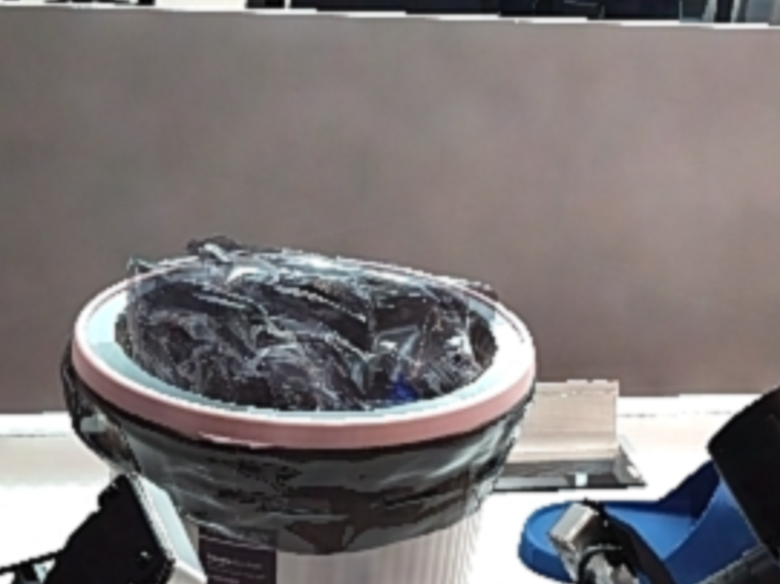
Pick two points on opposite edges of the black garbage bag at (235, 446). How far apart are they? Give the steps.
Actual size ~ 22.5 cm
Edge pixels: (77, 435), (503, 466)
Apparent size = sqrt((503 - 77)**2 + (466 - 435)**2) = 427 px
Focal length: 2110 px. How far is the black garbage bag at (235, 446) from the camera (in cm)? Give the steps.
Depth = focal length * actual size / apparent size = 2110 * 22.5 / 427 = 111.2 cm
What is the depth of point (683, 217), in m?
1.718
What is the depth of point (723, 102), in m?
1.694
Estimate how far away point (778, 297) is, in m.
1.769
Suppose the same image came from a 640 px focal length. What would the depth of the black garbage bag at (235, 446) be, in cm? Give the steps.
Depth = focal length * actual size / apparent size = 640 * 22.5 / 427 = 33.7 cm
